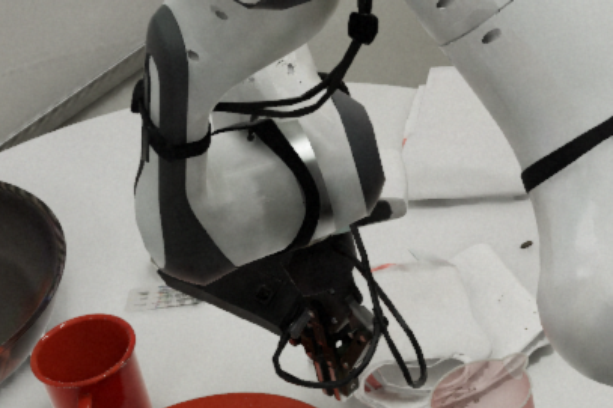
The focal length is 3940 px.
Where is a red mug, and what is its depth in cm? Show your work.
Location: (94, 363)
Edges: (49, 401), (136, 357)
Size in the image = √((136 − 49)² + (401 − 357)²) = 97 px
True size ≈ 8.1 cm
Depth = focal length × true size ÷ size in the image = 3940 × 8.1 ÷ 97 = 329.0 cm
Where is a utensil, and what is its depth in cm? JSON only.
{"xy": [172, 303], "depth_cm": 342.6}
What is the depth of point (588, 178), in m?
2.429
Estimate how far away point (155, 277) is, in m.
3.465
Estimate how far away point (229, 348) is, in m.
3.361
